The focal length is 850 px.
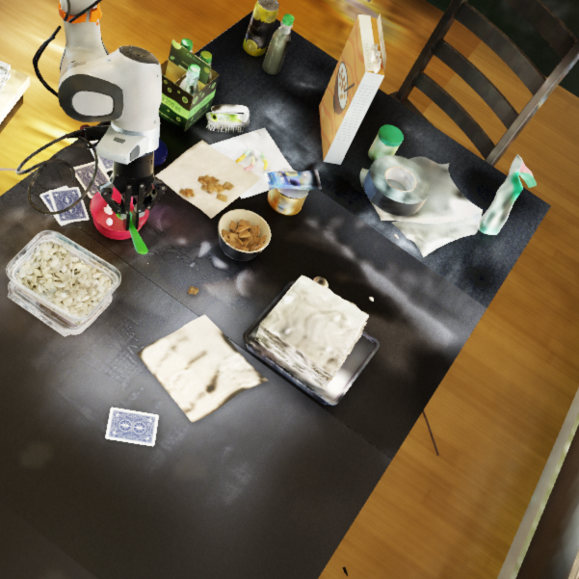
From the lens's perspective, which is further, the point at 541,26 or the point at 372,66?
the point at 541,26

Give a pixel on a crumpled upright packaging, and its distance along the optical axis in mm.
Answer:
(501, 208), 2020 mm

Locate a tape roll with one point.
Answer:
(381,167)

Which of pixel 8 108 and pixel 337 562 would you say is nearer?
pixel 8 108

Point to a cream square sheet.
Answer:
[181,354]

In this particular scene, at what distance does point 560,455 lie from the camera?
256.6 cm

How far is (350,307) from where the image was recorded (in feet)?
5.63

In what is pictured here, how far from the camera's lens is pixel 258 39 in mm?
2154

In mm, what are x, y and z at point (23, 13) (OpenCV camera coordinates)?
(-968, -1003, 3109)

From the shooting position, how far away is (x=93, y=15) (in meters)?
1.50

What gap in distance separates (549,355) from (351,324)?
4.756 ft

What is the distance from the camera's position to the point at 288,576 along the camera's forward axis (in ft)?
4.82

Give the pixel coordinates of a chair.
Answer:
(570, 45)

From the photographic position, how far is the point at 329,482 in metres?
1.59

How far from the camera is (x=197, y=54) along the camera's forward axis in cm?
214.4

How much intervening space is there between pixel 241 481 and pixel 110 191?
59.3cm

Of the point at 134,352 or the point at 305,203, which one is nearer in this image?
the point at 134,352

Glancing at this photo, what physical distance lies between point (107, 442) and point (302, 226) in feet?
2.24

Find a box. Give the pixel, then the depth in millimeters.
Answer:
(361, 86), 1865 millimeters

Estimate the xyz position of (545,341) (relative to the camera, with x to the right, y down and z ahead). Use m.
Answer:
(0.888, 0.180, 2.947)

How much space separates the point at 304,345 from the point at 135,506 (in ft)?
1.43

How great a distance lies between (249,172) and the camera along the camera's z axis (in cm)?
196.4
